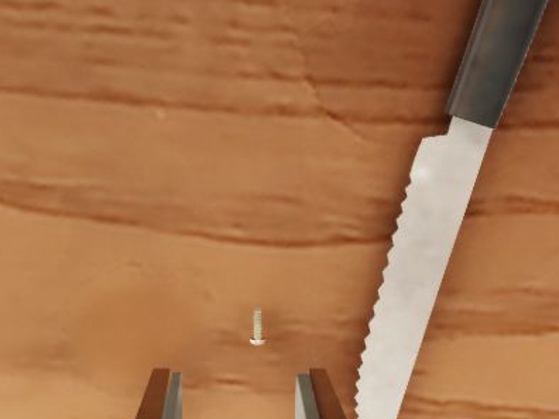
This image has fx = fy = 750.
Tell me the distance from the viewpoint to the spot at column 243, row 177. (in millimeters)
Approx. 188 mm.
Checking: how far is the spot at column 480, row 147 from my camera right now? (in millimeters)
Approx. 185 mm.
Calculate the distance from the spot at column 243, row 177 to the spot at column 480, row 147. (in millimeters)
Approx. 58 mm.
